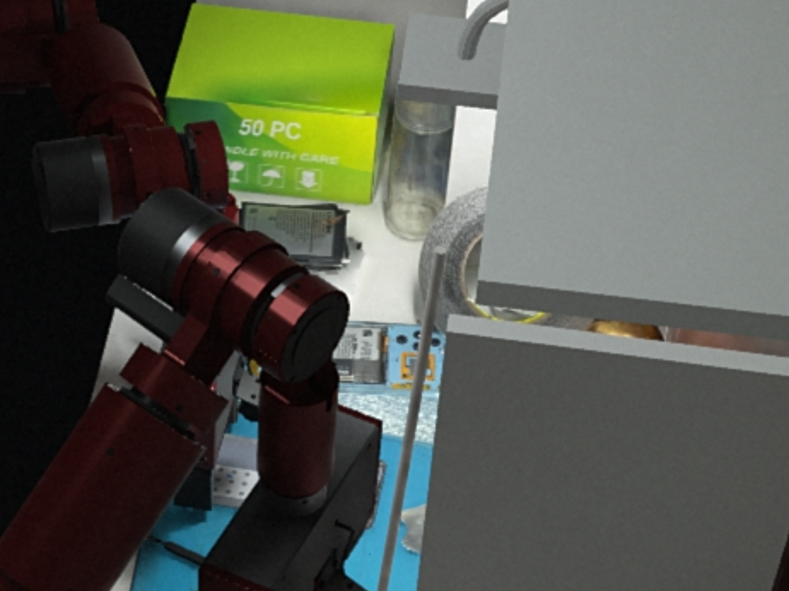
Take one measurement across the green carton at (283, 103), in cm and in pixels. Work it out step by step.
Actual size ≈ 18.1 cm
Endpoints: (167, 90), (387, 115)
Size in pixels = √((387 − 167)² + (115 − 90)²) = 221 px
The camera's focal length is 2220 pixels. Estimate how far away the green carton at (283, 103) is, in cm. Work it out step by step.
Depth = focal length × actual size / size in pixels = 2220 × 18.1 / 221 = 181.8 cm
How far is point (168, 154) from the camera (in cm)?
141.0
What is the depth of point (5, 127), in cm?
307.0
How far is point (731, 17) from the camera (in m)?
1.185
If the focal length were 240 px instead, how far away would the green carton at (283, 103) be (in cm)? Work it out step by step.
Depth = focal length × actual size / size in pixels = 240 × 18.1 / 221 = 19.7 cm
